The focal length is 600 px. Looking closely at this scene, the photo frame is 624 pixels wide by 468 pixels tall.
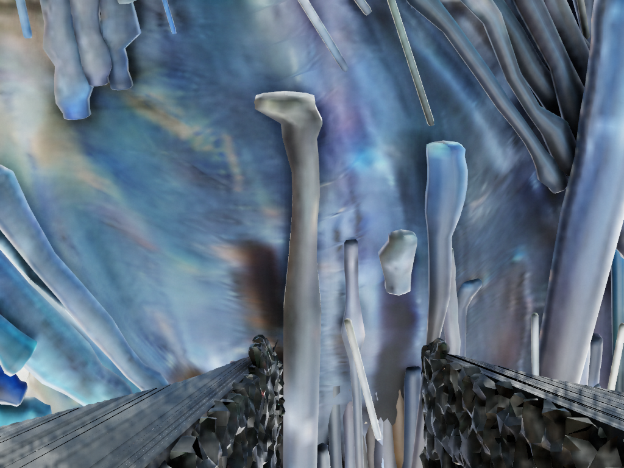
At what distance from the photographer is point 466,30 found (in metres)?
0.107

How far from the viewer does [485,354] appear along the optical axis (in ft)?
0.433

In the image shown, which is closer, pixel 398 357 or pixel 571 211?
pixel 571 211

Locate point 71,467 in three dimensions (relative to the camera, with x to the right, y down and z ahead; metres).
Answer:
(-0.013, 0.013, 0.033)

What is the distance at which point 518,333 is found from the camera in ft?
0.422

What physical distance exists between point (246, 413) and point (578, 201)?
6.7 centimetres

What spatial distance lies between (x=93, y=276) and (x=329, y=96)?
0.053 metres

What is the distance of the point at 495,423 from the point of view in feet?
0.214

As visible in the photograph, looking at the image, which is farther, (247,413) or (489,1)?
(489,1)

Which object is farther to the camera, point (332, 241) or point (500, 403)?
point (332, 241)

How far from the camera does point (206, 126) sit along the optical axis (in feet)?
0.343

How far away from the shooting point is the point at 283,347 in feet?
0.378

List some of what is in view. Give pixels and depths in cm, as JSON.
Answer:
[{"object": "long thin rod", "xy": [298, 402], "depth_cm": 11.3}]

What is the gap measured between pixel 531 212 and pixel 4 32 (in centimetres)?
10.3

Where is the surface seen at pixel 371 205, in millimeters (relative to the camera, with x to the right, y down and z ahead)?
(11, -5, 107)

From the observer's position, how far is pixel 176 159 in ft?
0.333

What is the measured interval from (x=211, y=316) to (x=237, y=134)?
0.108 feet

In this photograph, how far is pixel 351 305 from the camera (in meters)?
0.115
